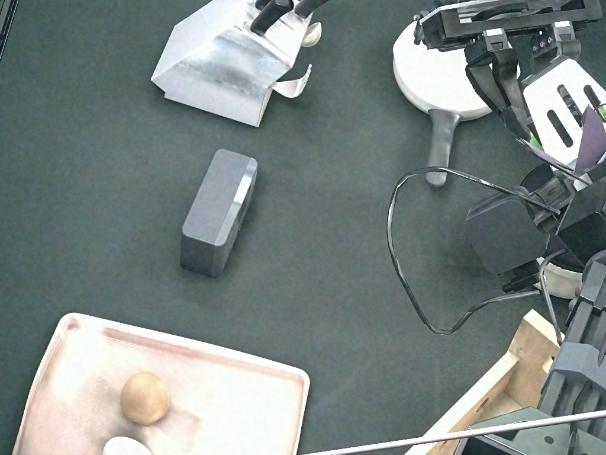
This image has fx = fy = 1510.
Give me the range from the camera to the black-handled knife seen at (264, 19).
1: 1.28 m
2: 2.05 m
1
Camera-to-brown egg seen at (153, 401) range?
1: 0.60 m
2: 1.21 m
2
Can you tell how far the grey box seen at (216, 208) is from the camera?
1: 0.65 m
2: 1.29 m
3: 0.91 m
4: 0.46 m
2
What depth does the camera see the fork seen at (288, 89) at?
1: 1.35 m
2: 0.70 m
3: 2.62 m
1
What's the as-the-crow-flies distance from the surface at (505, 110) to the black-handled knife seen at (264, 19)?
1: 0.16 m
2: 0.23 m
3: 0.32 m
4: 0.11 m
2
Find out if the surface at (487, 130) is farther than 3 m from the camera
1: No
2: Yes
1
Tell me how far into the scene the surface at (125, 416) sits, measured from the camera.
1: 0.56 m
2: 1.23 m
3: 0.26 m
2
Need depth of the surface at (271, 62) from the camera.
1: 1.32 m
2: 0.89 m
1
